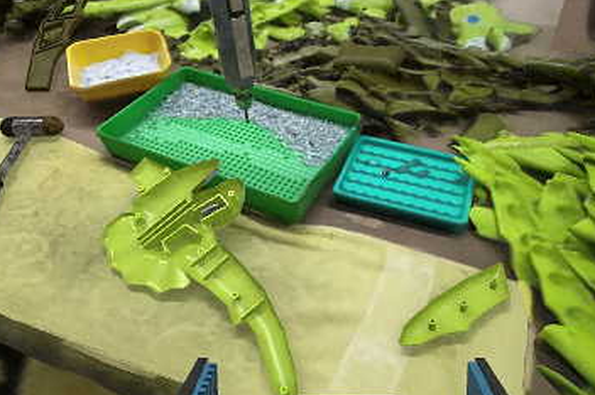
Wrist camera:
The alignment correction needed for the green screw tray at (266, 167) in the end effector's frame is 7.2 cm left and 2.1 cm up.
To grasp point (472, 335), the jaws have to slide right.
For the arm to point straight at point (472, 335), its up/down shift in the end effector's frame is 8.2 cm down.
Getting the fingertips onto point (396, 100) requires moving 7.0 cm right, 8.8 cm up and 42.7 cm forward.
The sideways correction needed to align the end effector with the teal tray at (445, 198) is 10.5 cm right.
